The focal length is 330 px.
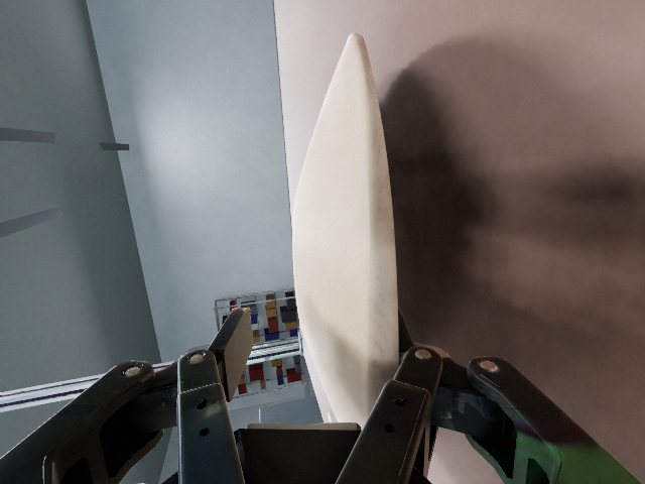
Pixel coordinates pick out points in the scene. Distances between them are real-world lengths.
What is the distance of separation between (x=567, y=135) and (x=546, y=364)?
4.03 inches

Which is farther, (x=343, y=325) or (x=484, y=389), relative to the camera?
(x=343, y=325)

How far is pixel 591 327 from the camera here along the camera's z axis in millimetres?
132

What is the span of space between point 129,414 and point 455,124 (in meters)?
0.212

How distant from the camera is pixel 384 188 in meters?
0.115

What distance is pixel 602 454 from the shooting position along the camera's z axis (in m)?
0.070

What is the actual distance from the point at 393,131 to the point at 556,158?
0.525ft

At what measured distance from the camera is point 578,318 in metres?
0.137

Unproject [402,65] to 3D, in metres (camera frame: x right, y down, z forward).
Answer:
(0.062, -0.136, 0.254)

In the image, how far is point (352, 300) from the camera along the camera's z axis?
0.405 feet

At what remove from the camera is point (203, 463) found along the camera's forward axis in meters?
0.068

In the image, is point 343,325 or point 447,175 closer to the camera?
point 343,325

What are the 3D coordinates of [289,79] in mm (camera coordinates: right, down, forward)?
(-76, -380, 773)

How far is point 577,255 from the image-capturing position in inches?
5.27

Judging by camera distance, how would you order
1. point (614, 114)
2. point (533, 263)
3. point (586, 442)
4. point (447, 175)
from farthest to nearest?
point (447, 175), point (533, 263), point (614, 114), point (586, 442)

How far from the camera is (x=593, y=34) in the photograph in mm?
119
